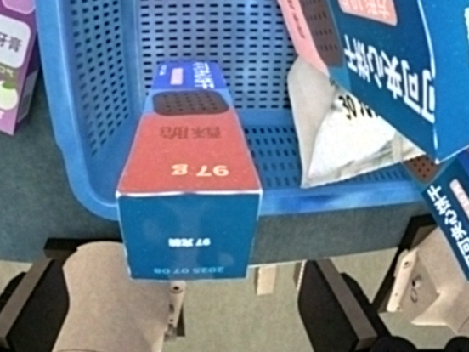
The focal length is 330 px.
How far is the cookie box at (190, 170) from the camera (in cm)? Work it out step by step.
Physical size ~ 5.2 cm
Edge pixels: (123, 172), (255, 169)
Size in pixels = sqrt((255 - 123)**2 + (172 - 169)**2) = 132 px
Depth = focal length * physical size / size in pixels = 330 * 5.2 / 132 = 13.0 cm
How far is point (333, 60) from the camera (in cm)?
19.5
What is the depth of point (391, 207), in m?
0.39
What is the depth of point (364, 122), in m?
0.21
